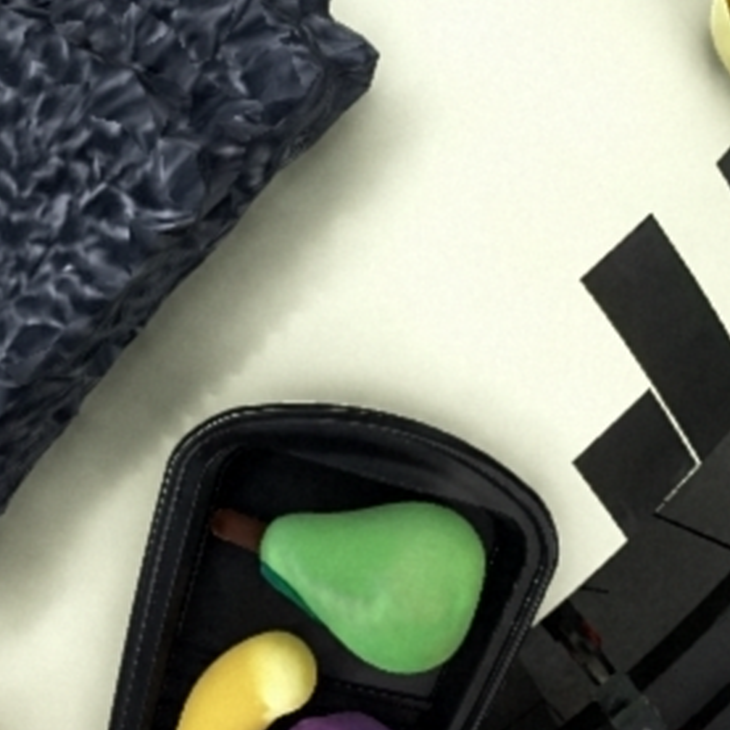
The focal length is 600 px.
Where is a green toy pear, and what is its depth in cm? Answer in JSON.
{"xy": [433, 565], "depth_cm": 18.1}
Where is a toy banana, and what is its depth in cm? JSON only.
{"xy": [259, 673], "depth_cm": 19.7}
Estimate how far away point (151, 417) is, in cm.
23.5
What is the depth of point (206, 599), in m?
0.240
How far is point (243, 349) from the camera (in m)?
0.233
